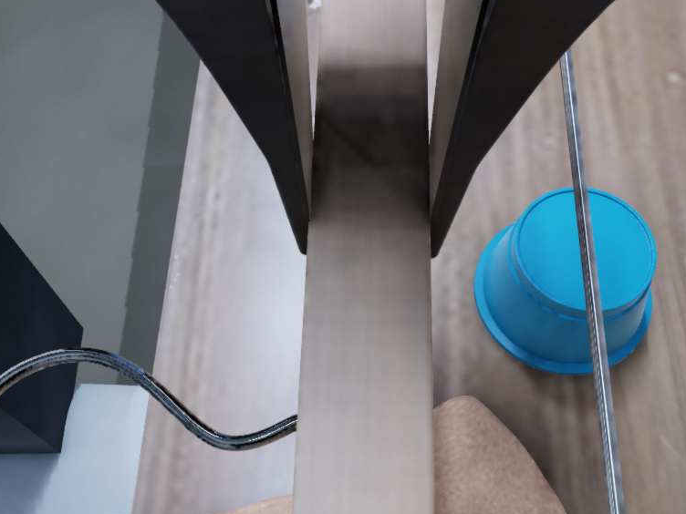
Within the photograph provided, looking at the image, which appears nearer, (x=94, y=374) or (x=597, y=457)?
(x=597, y=457)

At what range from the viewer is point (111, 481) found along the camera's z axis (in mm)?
809

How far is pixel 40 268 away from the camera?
4.358ft

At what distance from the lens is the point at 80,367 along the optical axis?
1.248 meters

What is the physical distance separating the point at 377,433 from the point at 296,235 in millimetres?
51

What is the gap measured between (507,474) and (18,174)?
1286 mm

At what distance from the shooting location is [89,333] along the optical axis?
127.4 centimetres

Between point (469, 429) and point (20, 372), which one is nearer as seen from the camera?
point (20, 372)

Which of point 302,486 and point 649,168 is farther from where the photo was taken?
point 649,168

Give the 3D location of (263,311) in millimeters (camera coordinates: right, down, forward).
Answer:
(-34, 23, 352)

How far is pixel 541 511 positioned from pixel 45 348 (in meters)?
0.600

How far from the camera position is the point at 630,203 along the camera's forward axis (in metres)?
0.373

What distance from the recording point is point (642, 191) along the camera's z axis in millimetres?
376

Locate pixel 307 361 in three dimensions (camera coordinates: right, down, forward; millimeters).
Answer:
(-7, 22, 169)

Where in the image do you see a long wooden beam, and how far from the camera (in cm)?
[371, 263], 17.8 cm

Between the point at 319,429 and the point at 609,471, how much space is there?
5.8cm

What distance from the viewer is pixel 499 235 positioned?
36.3 centimetres

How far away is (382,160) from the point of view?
0.190 metres
